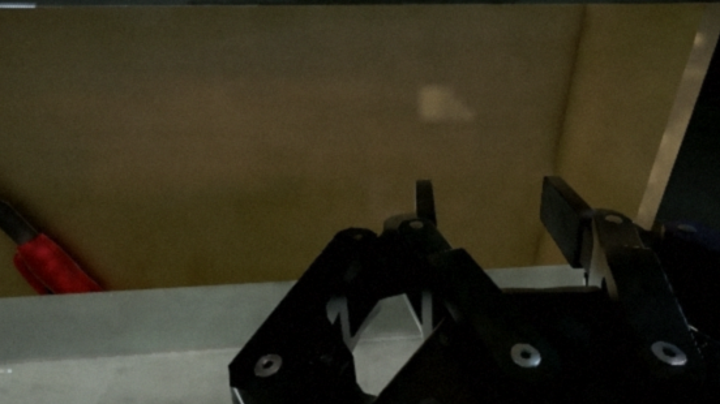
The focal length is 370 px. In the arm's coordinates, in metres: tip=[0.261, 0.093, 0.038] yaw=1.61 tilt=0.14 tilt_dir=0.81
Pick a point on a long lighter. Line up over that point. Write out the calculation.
Long lighter: pixel (46, 267)
Spot straight below the gripper: (434, 105)
Error right in the picture ≈ -0.313 m
Error up in the picture ≈ -0.106 m
Picture right, in the arm's axes = (cos(yaw), sin(yaw)) = (cos(1.61), sin(1.61)) = (-0.039, 0.999)
Picture up, in the arm's axes = (-sin(yaw), cos(yaw)) = (-0.999, -0.039)
Move = error right × picture right + error up × picture up = -0.313 × (-0.039, 0.999) + (-0.106) × (-0.999, -0.039) = (0.118, -0.309) m
Target = tip + move = (0.261, 0.093) + (0.118, -0.309) = (0.379, -0.216) m
Length of the move = √(0.118² + (-0.309)²) = 0.331 m
Lined up to begin with (within 0.02 m)? 0.331 ≥ 0.02, so no
